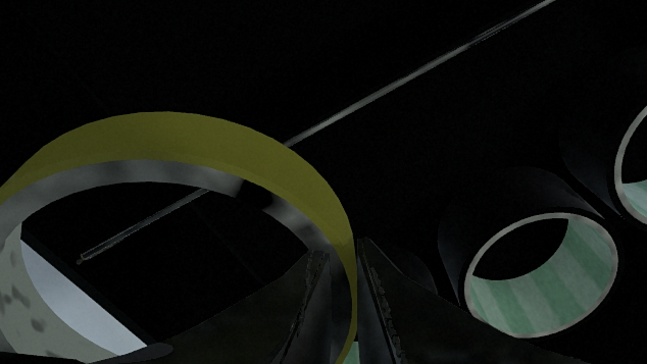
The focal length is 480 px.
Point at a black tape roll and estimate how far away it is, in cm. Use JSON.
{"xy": [547, 305], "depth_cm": 27.8}
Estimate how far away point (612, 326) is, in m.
0.258
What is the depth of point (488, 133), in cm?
26.2
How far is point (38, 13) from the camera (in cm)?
22.4
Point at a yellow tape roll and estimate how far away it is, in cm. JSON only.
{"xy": [161, 157], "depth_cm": 8.6}
